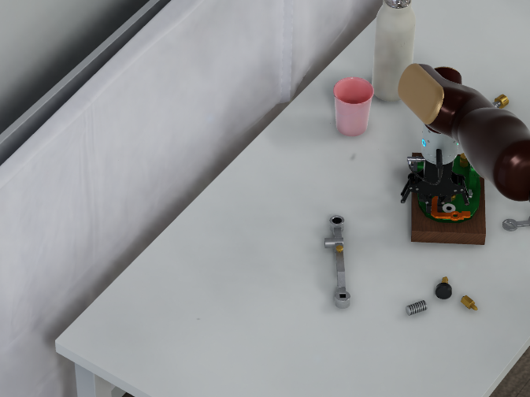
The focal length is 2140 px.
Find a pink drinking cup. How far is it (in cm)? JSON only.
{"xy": [352, 122], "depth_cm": 357.8}
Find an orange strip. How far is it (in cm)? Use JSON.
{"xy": [434, 212], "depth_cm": 340.8}
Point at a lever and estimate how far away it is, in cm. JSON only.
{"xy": [338, 226], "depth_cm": 344.1}
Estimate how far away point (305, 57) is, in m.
3.777
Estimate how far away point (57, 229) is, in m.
3.313
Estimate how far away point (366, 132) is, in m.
3.614
